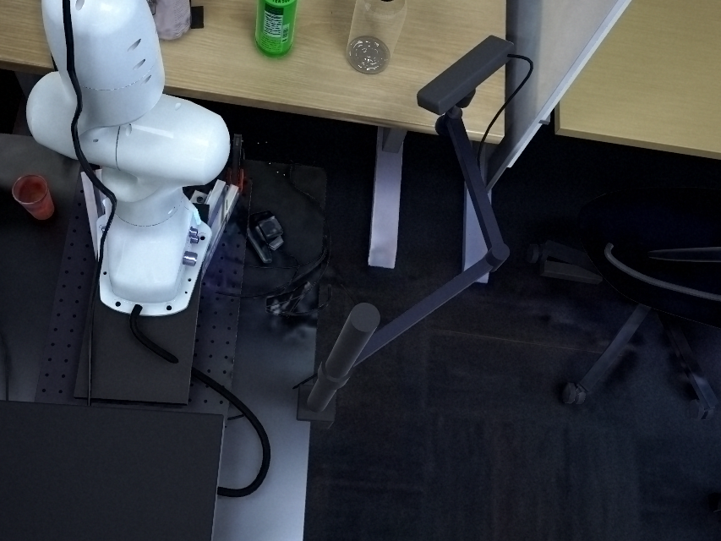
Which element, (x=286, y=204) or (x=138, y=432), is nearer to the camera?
(x=138, y=432)

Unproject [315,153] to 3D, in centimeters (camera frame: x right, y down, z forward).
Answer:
(-13.2, -34.5, 232.2)

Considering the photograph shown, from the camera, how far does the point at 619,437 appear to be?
7.117 feet

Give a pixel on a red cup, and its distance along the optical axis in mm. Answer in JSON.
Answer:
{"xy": [35, 188], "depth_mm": 1347}

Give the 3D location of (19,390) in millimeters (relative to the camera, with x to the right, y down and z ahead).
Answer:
(-548, 192, 1272)

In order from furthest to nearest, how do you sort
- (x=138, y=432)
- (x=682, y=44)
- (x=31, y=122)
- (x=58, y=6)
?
(x=682, y=44) → (x=138, y=432) → (x=31, y=122) → (x=58, y=6)

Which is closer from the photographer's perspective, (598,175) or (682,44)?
(682,44)

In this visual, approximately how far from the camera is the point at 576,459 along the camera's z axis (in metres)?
2.13

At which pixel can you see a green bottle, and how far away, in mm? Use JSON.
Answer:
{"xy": [279, 30], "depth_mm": 1365}

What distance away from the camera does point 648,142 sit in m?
1.52

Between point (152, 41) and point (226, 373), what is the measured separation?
64.5 cm

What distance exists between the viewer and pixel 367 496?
6.594 feet

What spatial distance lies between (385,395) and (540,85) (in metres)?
1.01

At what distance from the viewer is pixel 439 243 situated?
89.96 inches

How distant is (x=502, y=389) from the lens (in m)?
2.16

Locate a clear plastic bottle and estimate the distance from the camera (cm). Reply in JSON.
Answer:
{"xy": [379, 43], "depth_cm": 136.6}

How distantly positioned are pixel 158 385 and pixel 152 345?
0.211 ft

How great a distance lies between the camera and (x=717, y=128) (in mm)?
1551

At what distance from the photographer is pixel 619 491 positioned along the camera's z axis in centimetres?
211.6

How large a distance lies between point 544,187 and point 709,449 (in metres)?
0.89
